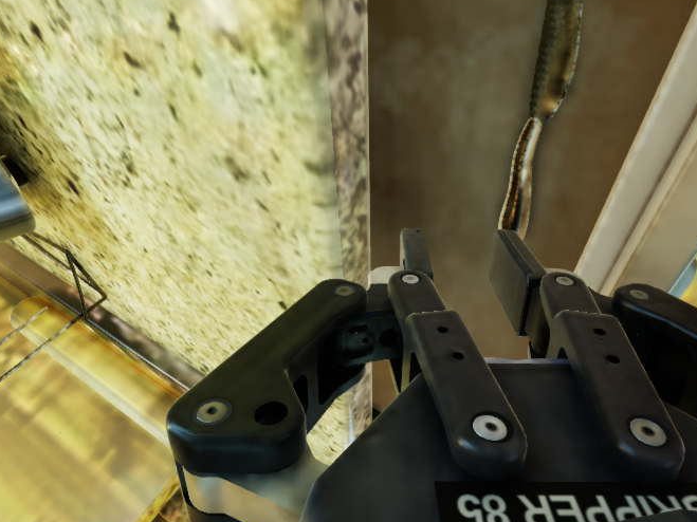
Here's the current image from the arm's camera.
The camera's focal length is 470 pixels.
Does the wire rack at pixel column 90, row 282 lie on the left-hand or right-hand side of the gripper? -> left
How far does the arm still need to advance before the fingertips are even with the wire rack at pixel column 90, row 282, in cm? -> 22.3
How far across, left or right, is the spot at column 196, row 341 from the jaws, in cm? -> left 17.3
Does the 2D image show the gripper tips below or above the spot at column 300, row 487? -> above
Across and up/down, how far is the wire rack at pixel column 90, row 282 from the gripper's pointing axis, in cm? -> left 28.8, down 13.4
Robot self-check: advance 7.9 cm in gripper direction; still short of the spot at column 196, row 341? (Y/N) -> Y
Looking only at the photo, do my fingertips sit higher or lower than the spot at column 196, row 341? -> higher
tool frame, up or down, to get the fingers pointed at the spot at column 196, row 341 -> down
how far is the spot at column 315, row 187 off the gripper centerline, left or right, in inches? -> left 2.0
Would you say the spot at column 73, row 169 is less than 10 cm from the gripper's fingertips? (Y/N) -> N
